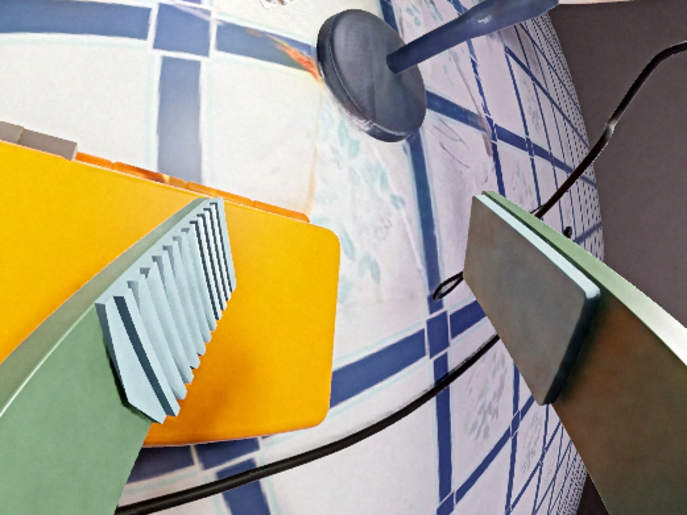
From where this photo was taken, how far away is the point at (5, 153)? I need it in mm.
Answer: Around 71 mm.
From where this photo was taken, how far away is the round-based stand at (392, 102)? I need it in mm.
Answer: Around 247 mm.
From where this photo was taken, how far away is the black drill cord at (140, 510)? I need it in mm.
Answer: Around 111 mm.
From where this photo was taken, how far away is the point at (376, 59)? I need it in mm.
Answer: Around 235 mm.
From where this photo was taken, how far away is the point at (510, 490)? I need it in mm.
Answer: Around 467 mm.
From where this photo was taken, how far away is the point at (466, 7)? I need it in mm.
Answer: Around 454 mm.
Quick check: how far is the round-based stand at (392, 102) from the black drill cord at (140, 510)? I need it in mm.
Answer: Around 307 mm.
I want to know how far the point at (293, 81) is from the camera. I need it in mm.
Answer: Around 208 mm.
